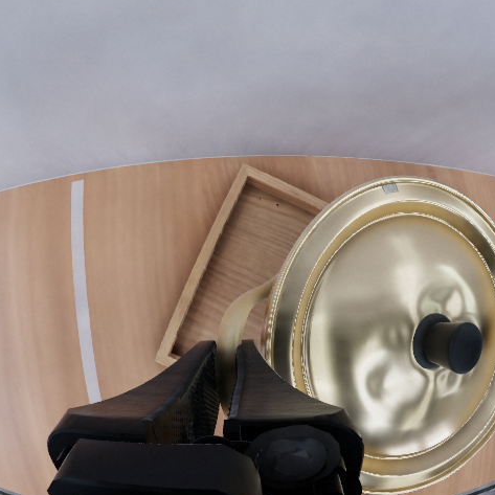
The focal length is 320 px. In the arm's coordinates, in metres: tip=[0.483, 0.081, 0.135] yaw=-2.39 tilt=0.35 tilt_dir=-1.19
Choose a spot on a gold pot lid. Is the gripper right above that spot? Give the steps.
Gold pot lid: pixel (378, 319)
Going straight down, the gripper lands at: (224, 331)
Gap right in the picture ≈ 0.066 m
Gap up in the picture ≈ 0.011 m
Picture right, in the arm's axes = (cos(yaw), sin(yaw)) = (cos(-2.39), sin(-2.39)) = (-0.731, -0.683)
Picture up, in the arm's axes = (-sin(yaw), cos(yaw)) = (0.683, -0.731)
Move = gap right × picture right + gap up × picture up = 0.066 × (-0.731, -0.683) + 0.011 × (0.683, -0.731) = (-0.041, -0.053) m
Target = tip + move = (0.483, 0.081) + (-0.041, -0.053) = (0.442, 0.028) m
Distance to move = √((-0.041)² + (-0.053)²) = 0.067 m
Lined up (within 0.02 m)? 0.067 ≥ 0.02, so no
